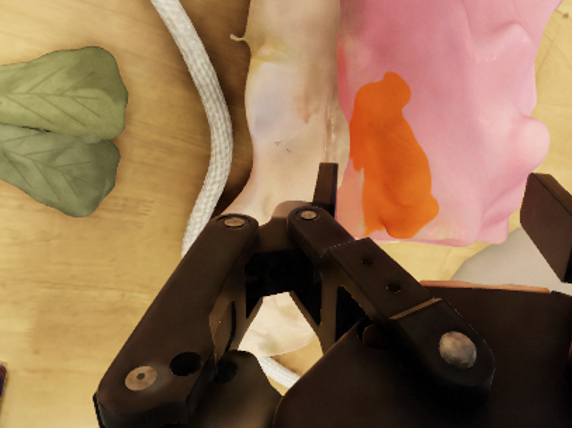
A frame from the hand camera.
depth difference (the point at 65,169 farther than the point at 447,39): 4.7 cm
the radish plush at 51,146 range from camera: 26.7 cm
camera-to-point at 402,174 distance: 21.2 cm
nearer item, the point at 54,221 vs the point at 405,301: the point at 405,301
